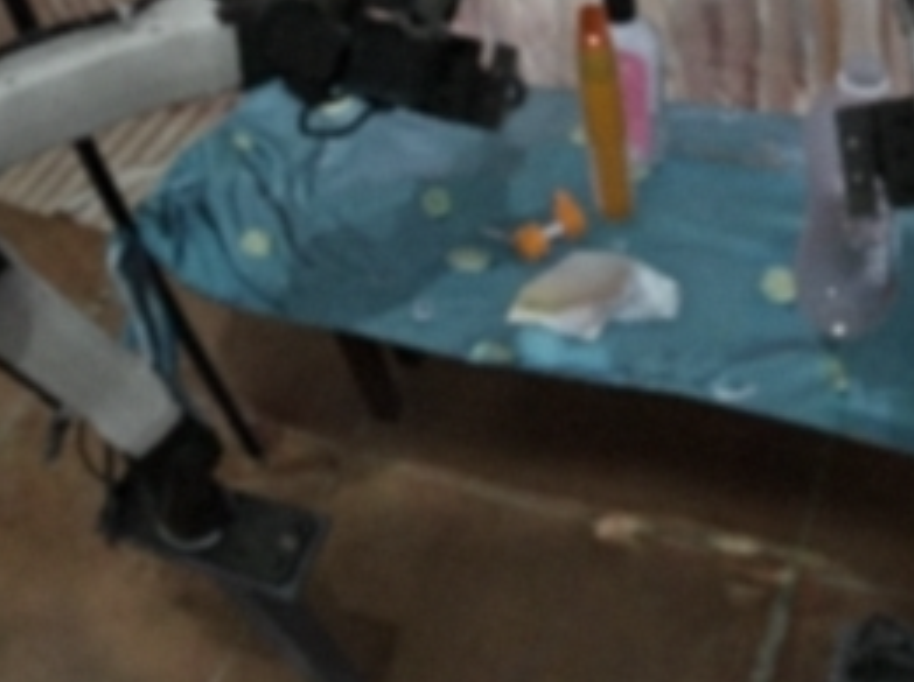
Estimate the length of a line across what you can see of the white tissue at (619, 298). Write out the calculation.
Actual span ≈ 14.8 cm
Edge pixels: (523, 286), (679, 306)
Apparent span = √((679 - 523)² + (306 - 286)²) = 157 px
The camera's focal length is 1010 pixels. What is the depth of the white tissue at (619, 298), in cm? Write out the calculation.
Distance = focal length · actual span / apparent span = 1010 · 14.8 / 157 = 95.2 cm
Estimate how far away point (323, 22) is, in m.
0.607
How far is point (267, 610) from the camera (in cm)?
85.5
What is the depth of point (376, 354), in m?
1.323
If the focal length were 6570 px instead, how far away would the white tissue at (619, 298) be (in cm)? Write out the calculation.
Distance = focal length · actual span / apparent span = 6570 · 14.8 / 157 = 619.3 cm
